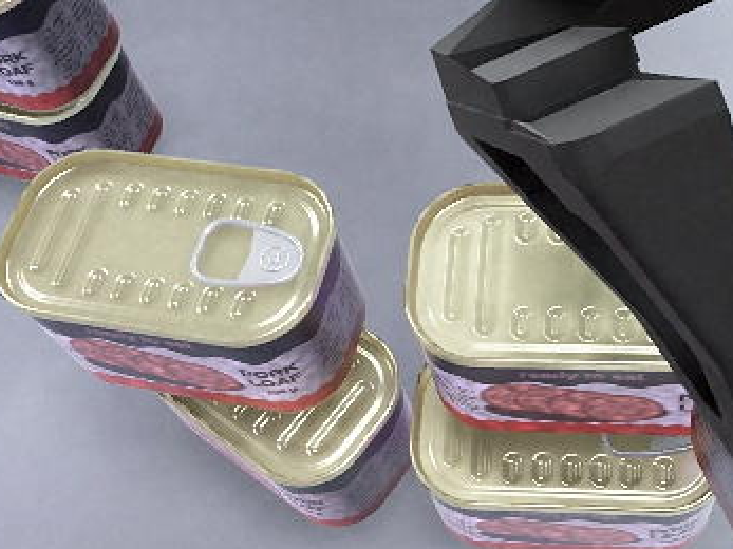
Let me know the depth of the spot at (275,345). Use cm. A rough figure will do.

Somewhere near 29 cm.

If I'm looking through this camera, how far away is the spot at (539,419), in cm? A rough figure will do.

I'd estimate 30 cm.

Which has the lower depth value, the spot at (322,509) or the spot at (658,150)?

It's the spot at (658,150).

What distance is there between the spot at (322,509) and the spot at (658,150), in cm? A rough figure will do.

Just about 26 cm.

